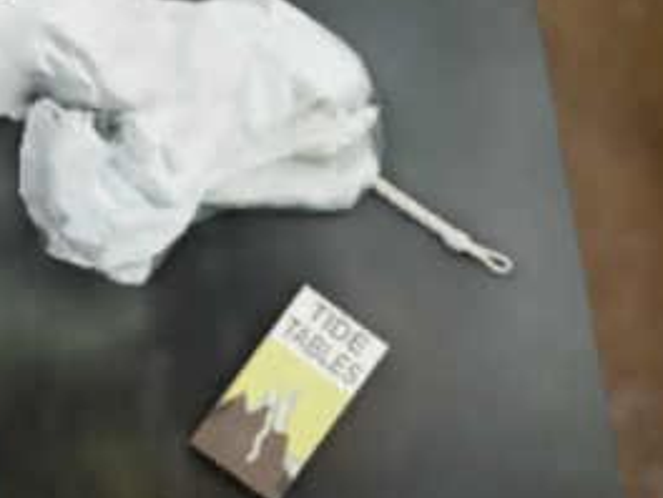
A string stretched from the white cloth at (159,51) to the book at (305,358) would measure 0.29 metres.
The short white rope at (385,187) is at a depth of 1.93 metres.
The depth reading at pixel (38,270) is 1.89 metres.
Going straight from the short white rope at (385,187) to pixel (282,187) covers 0.09 metres.
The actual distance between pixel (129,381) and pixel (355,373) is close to 0.20 metres.
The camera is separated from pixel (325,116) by 1.87 metres.
